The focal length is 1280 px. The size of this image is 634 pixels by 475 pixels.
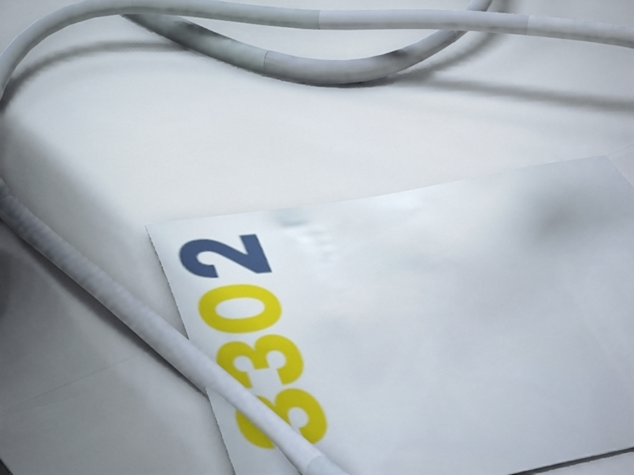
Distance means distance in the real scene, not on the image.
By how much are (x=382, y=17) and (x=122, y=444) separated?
0.690ft

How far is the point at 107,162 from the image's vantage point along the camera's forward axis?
449 mm

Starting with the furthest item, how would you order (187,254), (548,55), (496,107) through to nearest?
(548,55) > (496,107) > (187,254)

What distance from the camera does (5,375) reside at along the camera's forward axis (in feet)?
1.184

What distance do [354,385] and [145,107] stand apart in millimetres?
171

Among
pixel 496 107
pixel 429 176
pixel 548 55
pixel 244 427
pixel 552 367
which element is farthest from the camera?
pixel 548 55

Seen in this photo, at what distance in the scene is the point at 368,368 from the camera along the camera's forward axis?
360 millimetres

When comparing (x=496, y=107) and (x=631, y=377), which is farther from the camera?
(x=496, y=107)

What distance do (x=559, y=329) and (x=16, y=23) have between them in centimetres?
27.6

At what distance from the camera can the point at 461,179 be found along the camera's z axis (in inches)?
17.46

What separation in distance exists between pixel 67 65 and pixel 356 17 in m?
0.116

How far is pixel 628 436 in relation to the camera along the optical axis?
34.2 centimetres

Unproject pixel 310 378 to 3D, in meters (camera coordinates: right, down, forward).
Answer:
(-0.002, 0.039, 0.356)

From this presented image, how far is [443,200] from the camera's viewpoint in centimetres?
43.0

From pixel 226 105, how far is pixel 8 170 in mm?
86

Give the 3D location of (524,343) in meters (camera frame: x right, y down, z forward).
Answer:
(0.060, 0.031, 0.371)

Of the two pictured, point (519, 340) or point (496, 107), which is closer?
point (519, 340)

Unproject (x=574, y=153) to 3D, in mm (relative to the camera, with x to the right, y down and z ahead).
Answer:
(92, -30, 458)

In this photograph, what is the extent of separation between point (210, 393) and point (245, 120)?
0.151 meters

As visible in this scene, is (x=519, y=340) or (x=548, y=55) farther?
(x=548, y=55)

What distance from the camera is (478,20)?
18.60 inches

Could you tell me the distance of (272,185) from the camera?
0.439 metres

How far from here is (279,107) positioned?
48.1 centimetres
